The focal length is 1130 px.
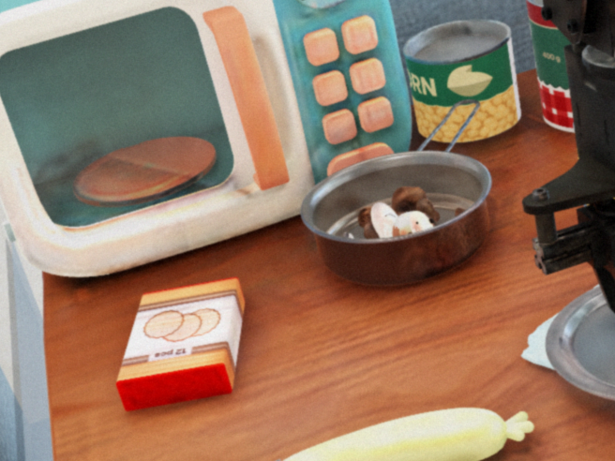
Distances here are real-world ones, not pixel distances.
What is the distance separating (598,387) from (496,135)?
297 mm

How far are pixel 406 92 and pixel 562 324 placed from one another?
0.701 feet

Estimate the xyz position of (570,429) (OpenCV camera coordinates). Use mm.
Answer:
(100, 76, 422)

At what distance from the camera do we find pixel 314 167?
0.619 meters

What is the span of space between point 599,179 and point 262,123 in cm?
22.9

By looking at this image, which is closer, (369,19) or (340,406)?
(340,406)

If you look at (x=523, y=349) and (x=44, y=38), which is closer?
(x=523, y=349)

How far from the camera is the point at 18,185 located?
1.889ft

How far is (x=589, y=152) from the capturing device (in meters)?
0.418

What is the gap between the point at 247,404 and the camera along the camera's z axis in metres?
0.484

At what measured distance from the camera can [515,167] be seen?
630mm

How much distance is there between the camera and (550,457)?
0.411 meters

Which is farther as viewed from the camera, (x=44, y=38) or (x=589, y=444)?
(x=44, y=38)

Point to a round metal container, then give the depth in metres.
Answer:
[458, 233], 0.535 metres

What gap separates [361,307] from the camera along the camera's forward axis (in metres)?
0.533

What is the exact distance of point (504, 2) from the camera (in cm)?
74.3

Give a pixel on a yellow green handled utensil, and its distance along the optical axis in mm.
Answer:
(435, 440), 406 mm

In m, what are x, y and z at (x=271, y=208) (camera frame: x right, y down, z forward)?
(-0.020, -0.012, 0.621)

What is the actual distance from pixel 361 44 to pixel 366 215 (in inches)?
3.54
